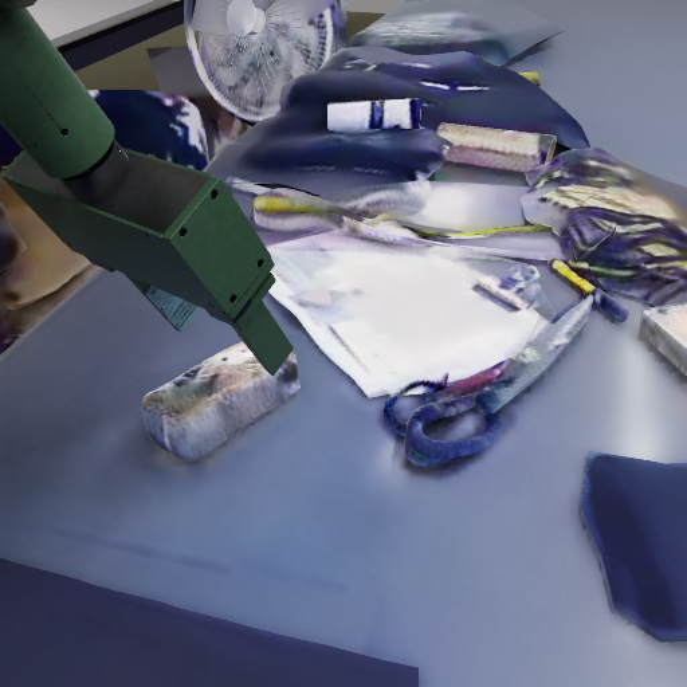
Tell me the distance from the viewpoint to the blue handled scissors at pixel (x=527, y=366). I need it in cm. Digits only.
64.4

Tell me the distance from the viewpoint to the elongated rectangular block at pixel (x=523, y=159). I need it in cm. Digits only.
102.8

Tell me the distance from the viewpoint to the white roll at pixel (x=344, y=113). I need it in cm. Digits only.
108.5

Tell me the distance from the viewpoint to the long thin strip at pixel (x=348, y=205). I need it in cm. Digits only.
93.4

